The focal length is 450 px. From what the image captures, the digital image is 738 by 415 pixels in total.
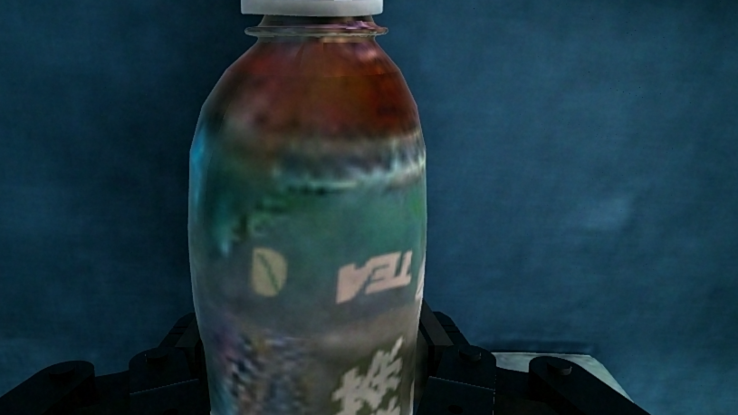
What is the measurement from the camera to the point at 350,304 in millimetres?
96

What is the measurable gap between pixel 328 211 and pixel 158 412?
0.045m

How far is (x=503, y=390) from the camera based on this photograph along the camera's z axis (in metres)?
0.104

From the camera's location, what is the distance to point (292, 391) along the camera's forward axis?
4.12 inches

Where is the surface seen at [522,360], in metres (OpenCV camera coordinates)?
(0.057, 0.057, 0.175)

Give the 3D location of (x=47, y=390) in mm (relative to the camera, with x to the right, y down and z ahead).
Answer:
(-65, 37, 86)

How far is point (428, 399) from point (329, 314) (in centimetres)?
2.6

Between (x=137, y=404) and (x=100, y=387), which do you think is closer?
(x=137, y=404)

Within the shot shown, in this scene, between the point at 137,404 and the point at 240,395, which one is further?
the point at 240,395

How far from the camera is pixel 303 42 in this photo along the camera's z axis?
0.087 meters

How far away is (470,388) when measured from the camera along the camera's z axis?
86 millimetres

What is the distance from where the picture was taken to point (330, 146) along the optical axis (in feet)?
0.276

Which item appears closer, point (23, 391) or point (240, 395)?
point (23, 391)

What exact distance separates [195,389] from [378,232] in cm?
4.5

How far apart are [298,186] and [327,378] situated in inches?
1.88

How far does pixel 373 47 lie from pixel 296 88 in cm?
2.1

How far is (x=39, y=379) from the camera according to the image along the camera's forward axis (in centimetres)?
9.0

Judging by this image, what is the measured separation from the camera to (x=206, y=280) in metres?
0.096

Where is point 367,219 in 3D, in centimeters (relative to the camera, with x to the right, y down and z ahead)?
(-0.1, 0.2, 9.0)

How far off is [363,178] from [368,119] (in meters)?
0.012

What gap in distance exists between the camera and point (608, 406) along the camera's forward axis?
9.1 cm
